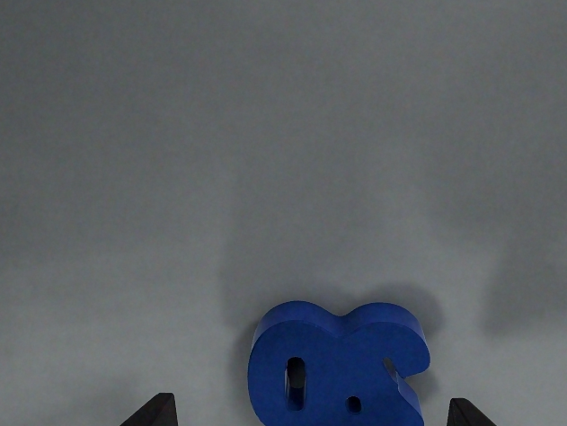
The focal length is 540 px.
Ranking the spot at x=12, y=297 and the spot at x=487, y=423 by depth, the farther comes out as the spot at x=12, y=297.
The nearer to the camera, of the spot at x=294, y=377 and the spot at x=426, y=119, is the spot at x=426, y=119.
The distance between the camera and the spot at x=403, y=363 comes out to eleven centimetres.
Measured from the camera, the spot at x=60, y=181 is eleven centimetres away.
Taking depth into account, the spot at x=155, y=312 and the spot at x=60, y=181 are four centimetres apart.
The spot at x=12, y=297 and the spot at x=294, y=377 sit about seven centimetres from each other.
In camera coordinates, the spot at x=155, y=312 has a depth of twelve centimetres.
